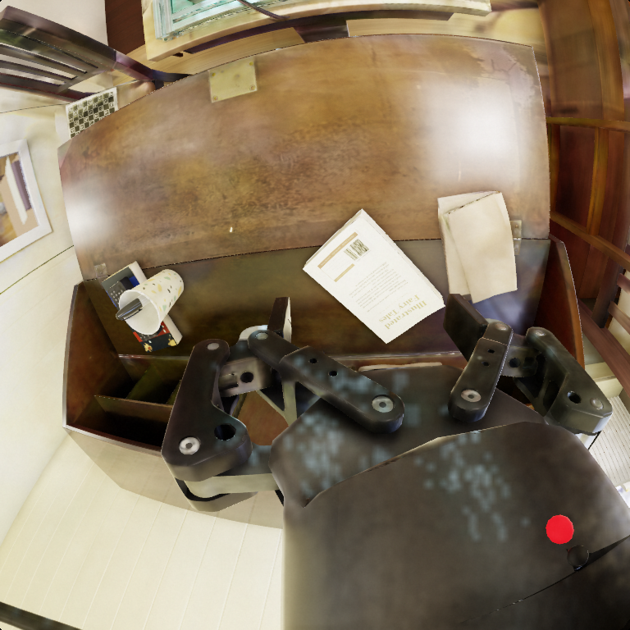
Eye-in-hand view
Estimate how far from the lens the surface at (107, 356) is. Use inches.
26 in.
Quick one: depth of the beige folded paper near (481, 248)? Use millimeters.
425 mm.
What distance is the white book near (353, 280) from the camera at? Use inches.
18 in.
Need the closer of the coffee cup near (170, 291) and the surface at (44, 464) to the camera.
The coffee cup near (170, 291).
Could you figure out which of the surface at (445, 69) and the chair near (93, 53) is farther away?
The chair near (93, 53).
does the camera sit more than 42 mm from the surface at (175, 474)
Yes.
